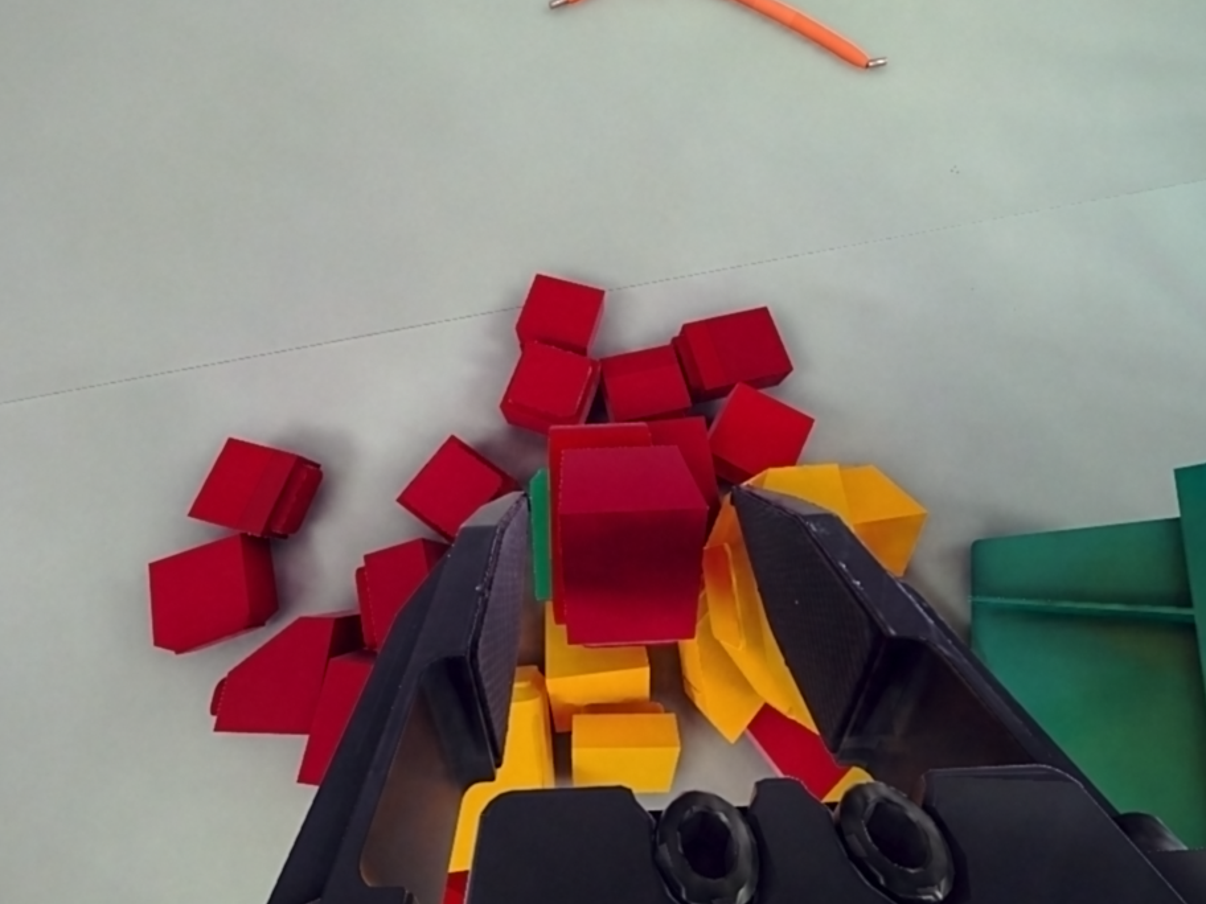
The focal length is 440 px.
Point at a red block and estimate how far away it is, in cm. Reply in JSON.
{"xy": [202, 588], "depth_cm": 15.2}
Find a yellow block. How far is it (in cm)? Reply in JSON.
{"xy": [604, 743], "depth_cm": 12.8}
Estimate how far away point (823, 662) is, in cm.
6.7
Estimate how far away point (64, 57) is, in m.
0.249
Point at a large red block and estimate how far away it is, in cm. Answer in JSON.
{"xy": [612, 512], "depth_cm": 9.2}
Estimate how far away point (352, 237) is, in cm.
21.6
